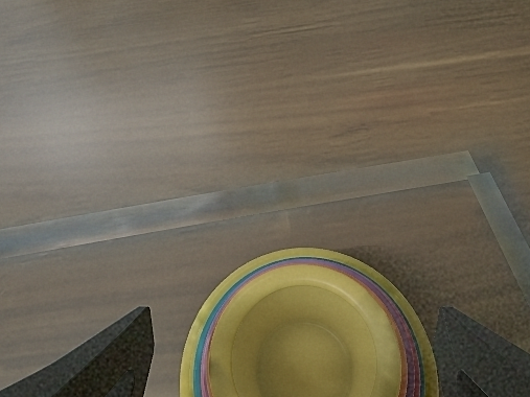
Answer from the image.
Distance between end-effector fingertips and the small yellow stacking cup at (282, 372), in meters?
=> 0.048
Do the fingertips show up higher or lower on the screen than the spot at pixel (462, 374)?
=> higher
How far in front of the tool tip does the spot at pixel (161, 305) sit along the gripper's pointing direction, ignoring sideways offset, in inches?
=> 3.1
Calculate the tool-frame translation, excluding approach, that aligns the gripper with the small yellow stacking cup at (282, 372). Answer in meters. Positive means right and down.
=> (-0.002, 0.041)
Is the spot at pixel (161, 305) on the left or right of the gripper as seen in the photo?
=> left
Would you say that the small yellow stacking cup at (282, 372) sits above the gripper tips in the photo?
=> no
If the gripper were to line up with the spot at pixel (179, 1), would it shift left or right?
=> left
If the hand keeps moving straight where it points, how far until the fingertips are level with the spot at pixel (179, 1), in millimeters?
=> 272
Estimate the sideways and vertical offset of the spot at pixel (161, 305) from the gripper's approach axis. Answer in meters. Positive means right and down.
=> (-0.061, 0.061)
